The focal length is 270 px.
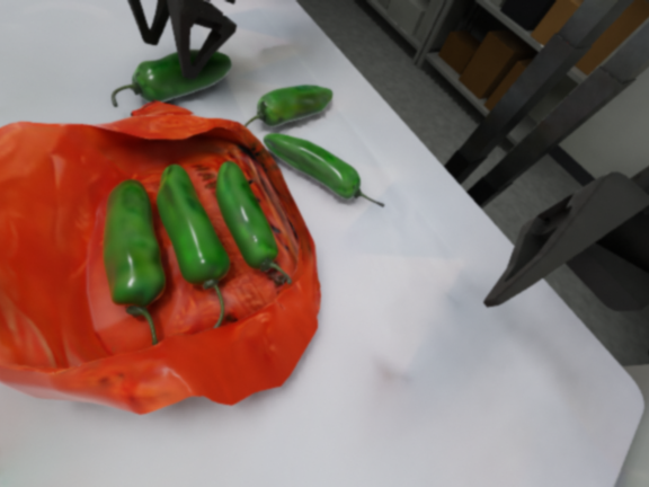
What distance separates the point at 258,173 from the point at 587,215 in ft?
0.941

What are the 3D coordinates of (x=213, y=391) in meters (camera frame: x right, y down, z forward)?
(-0.068, 0.093, 0.173)

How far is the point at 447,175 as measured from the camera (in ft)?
1.319

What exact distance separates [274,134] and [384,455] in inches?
13.33

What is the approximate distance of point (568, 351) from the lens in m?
0.299

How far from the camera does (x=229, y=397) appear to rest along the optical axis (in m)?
0.179

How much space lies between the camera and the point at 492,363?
0.274 metres

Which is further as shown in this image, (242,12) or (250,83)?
(242,12)

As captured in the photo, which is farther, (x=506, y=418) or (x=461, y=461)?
(x=506, y=418)

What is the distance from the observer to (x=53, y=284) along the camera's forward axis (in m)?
0.206

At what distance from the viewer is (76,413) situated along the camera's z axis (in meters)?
0.197

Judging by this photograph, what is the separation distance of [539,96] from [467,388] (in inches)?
23.36

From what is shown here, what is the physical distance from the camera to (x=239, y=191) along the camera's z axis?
26.1 centimetres

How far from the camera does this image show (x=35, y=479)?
0.589 ft

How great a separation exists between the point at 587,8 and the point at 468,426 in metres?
0.629

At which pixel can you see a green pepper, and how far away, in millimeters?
(177, 203), 242 millimeters

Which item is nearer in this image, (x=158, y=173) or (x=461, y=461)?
(x=461, y=461)

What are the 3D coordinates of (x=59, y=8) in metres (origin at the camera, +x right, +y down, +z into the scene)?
(-0.362, -0.323, 0.392)
